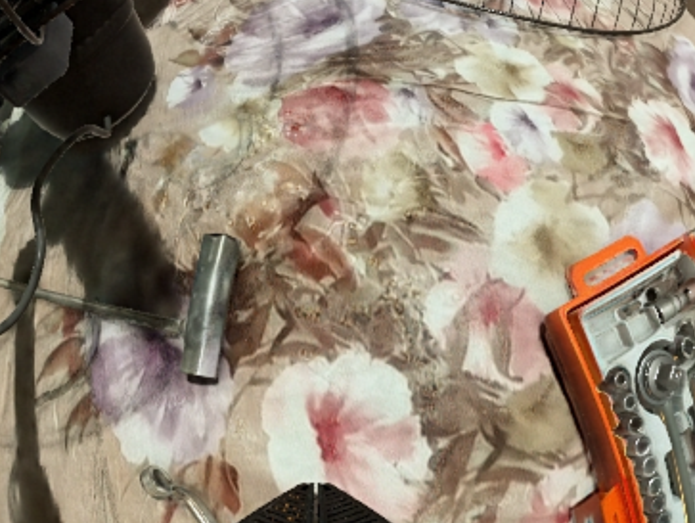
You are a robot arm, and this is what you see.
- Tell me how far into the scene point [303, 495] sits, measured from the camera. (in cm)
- ~12.1 centimeters
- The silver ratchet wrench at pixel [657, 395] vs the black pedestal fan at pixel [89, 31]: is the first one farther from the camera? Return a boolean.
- false
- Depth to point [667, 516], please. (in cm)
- ~13.5 centimeters
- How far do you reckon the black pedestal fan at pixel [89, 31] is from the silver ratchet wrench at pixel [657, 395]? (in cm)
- ~39.5 centimeters
